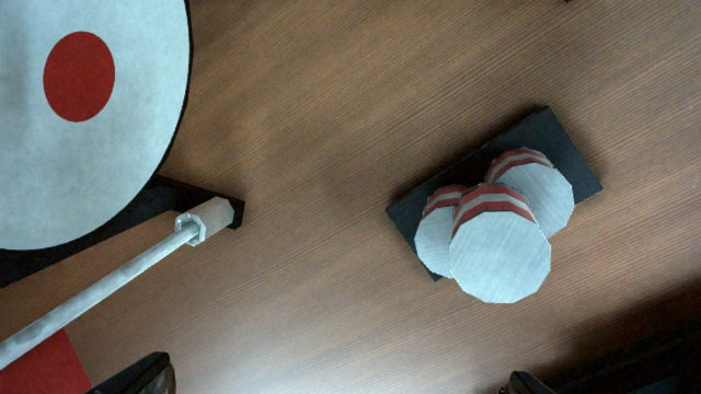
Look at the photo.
Query: what is distance of the surface at (x=148, y=340) to the camera
Give it in metres. Roughly is fine. Just the number.
Result: 0.41
Query: Is the surface at (x=592, y=327) in excess of 0.6 m from the lens? (yes/no)
Result: no
Query: Which is closer: the surface at (x=689, y=181), the can at (x=485, y=243)?
Result: can at (x=485, y=243)
Query: What is the distance between the camera and the flag at (x=34, y=363), in metres? Roughly is fine. Just the number.
Result: 0.20
